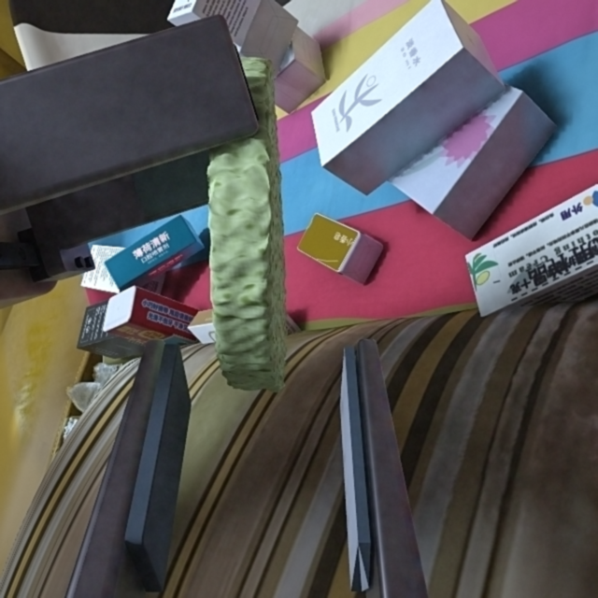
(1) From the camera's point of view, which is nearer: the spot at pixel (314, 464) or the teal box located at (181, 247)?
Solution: spot at pixel (314, 464)
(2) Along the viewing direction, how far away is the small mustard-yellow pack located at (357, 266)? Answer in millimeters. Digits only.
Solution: 345
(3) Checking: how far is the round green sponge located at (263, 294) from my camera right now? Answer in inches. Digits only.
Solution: 4.7
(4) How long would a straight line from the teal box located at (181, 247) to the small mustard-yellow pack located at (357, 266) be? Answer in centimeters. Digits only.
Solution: 17.7
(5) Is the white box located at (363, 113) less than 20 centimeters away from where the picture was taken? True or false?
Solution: False
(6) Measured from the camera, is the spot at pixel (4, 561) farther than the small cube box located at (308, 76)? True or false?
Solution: True
